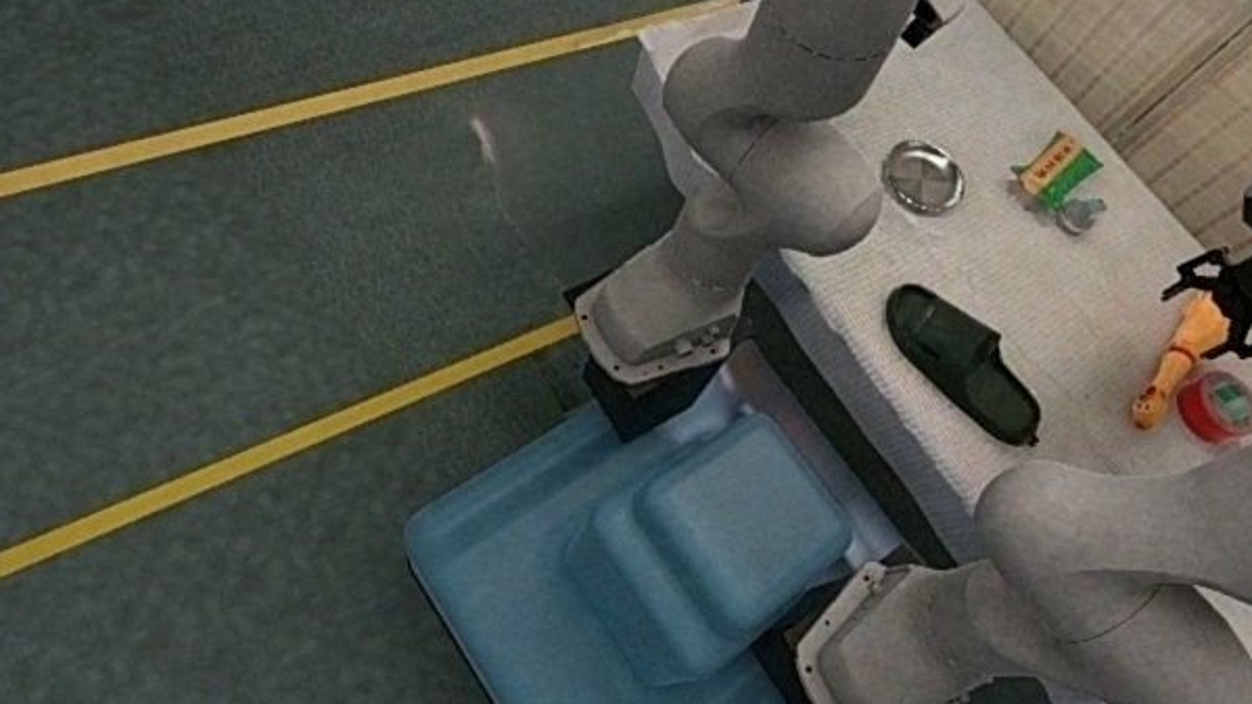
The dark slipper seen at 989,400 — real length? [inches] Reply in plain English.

Around 10.8 inches long.

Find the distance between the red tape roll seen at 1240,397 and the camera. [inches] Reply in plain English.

47.0 inches or so.

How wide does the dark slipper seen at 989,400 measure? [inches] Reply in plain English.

Approximately 4.4 inches.

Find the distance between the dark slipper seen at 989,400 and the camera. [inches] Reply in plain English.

It's roughly 43.6 inches from the lens.

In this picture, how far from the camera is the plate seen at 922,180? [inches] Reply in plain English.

About 50.1 inches.

